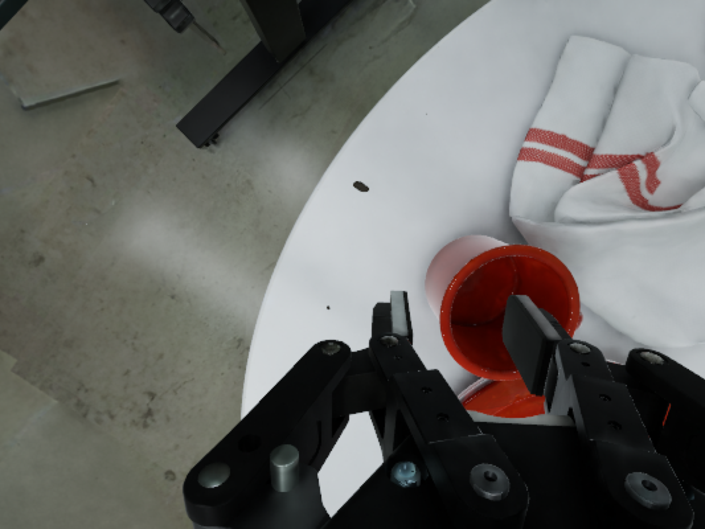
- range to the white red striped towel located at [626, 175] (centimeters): 28.8
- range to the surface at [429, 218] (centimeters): 31.9
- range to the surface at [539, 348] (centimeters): 12.8
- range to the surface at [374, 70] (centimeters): 97.3
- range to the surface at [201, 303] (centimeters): 109.3
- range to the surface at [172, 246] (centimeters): 105.6
